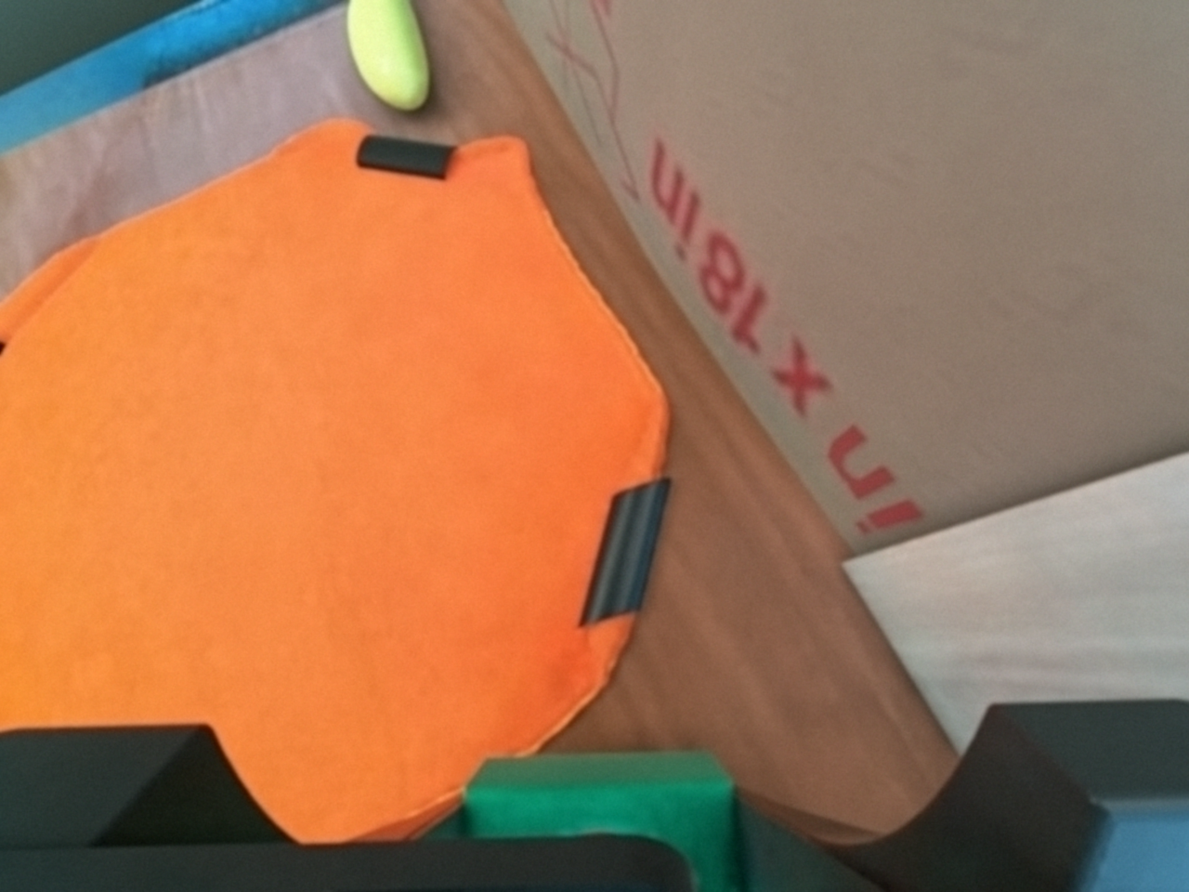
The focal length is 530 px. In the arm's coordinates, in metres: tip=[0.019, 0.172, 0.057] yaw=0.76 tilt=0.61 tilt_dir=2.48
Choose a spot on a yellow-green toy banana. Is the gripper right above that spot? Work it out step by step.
Yellow-green toy banana: pixel (386, 36)
Where the gripper would land: (605, 757)
Error right in the image ~ -0.087 m
Error up in the image ~ 0.293 m
Image right, in the arm's axes = (cos(yaw), sin(yaw)) = (cos(0.76), sin(0.76)) = (0.725, 0.689)
Image up, in the arm's axes = (-sin(yaw), cos(yaw)) = (-0.689, 0.725)
Move = error right * image right + error up * image up = -0.087 * (0.725, 0.689) + 0.293 * (-0.689, 0.725) = (-0.265, 0.152) m
New position = tip + move = (0.019, 0.172) + (-0.265, 0.152) = (-0.246, 0.324) m
Length of the move = sqrt((-0.265)**2 + 0.152**2) = 0.305 m
Lined up (within 0.02 m)? 0.305 >= 0.02, so no
